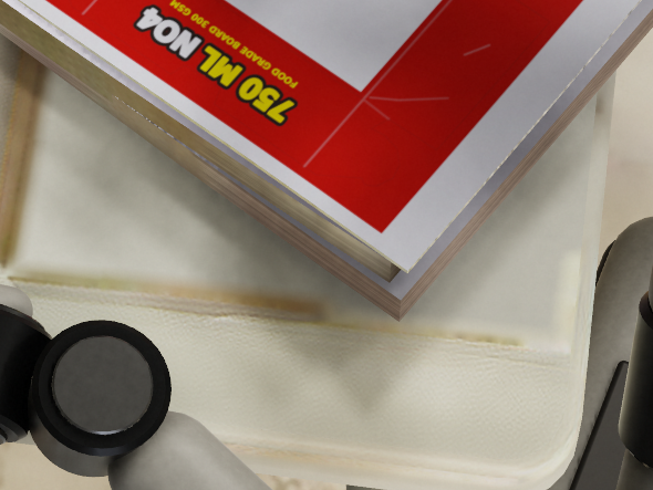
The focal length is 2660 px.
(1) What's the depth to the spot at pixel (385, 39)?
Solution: 1.4 metres
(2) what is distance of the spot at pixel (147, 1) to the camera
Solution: 1.4 metres
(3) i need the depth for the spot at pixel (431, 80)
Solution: 1.4 metres
